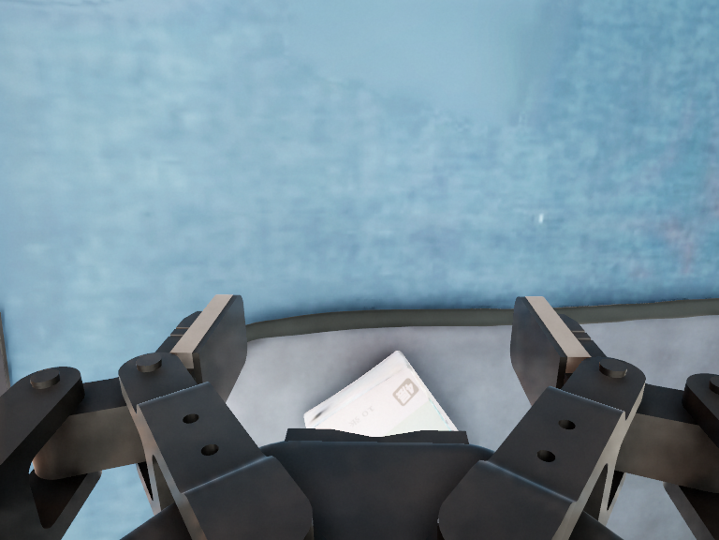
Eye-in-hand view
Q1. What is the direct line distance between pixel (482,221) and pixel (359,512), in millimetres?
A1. Around 179 millimetres.

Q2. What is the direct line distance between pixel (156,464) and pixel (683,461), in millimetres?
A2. Around 96 millimetres.

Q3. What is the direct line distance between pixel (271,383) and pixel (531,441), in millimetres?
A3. Around 174 millimetres.

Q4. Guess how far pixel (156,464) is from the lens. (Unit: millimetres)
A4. Around 85 millimetres.

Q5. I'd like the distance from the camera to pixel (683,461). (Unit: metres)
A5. Around 0.097 metres.

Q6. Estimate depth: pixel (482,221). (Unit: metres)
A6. Around 0.231 metres.

